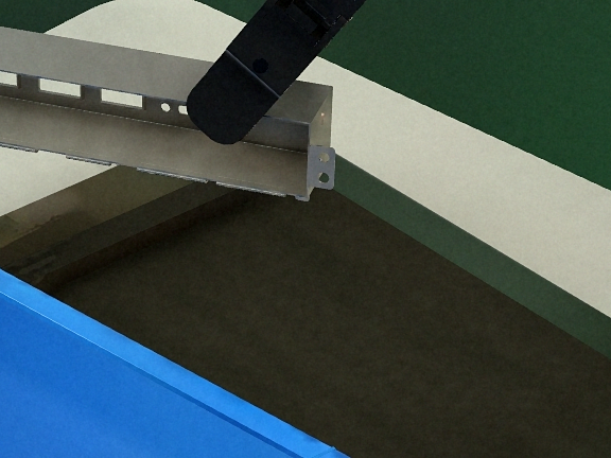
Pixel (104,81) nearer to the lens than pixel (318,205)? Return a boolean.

true

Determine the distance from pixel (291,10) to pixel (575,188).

0.686 m

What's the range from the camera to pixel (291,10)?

0.754 m

